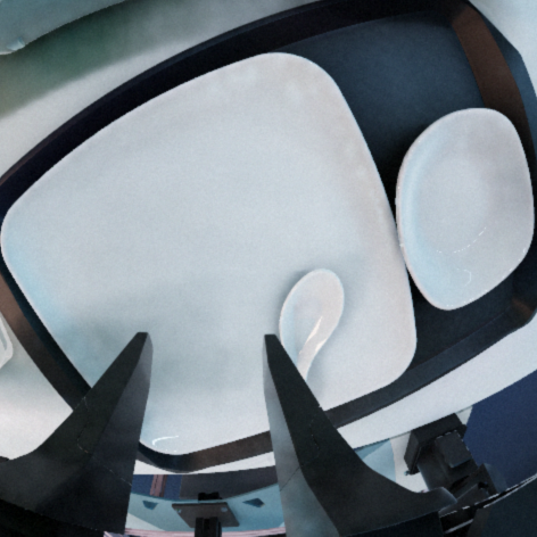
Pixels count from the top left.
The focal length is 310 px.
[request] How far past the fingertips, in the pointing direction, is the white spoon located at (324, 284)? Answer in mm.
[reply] 63 mm
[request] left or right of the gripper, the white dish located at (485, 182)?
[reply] Right
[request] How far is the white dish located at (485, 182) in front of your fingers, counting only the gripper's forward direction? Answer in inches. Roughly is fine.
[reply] 4 in
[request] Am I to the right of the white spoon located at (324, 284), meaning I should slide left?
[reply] No
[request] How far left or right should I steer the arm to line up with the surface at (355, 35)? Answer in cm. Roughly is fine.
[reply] Right by 9 cm
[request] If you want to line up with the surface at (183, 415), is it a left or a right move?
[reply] Left
